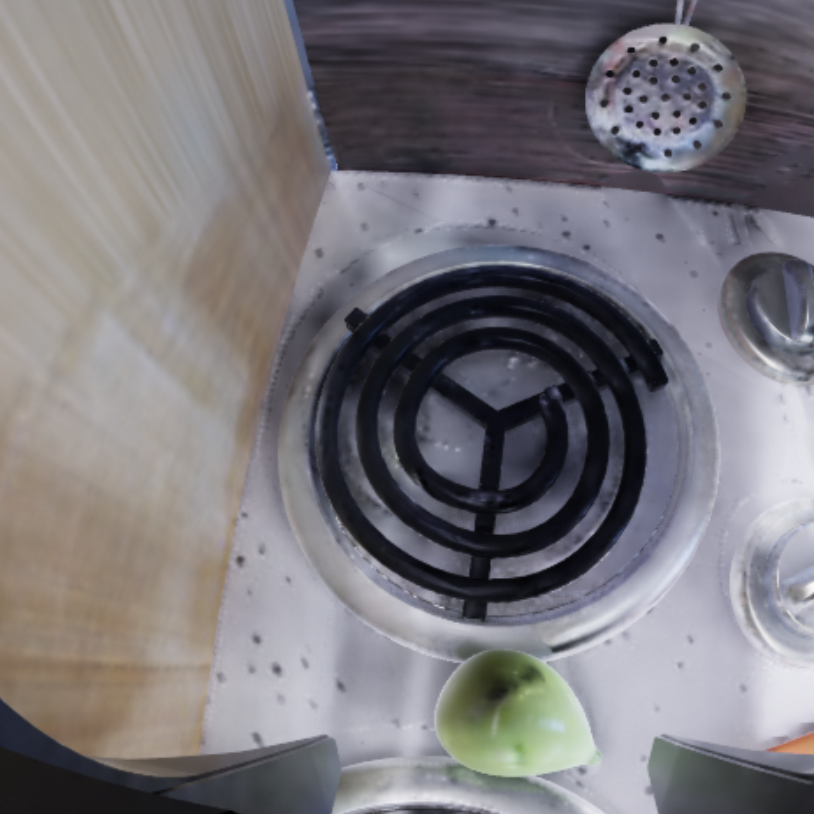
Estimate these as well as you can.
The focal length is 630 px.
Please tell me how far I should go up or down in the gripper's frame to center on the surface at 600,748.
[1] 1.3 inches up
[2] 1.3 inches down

2

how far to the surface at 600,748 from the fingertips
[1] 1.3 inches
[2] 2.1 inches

2

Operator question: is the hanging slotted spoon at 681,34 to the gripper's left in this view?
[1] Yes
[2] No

2

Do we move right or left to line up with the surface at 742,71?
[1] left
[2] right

2

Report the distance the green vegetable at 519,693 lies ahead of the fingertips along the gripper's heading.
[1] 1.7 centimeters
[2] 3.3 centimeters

1

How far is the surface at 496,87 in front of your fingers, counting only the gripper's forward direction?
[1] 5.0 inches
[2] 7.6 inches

1

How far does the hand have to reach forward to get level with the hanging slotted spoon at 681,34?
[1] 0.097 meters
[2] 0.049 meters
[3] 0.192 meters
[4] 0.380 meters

1

